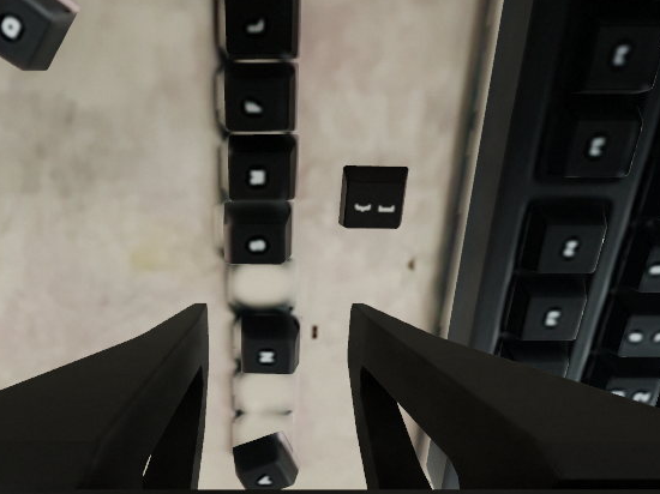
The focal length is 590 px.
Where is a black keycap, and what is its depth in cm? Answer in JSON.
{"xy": [384, 192], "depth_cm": 15.1}
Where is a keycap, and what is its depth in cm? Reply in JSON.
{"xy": [275, 468], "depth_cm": 18.6}
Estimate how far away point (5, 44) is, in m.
0.133
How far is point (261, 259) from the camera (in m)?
0.155
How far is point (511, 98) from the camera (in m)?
0.134
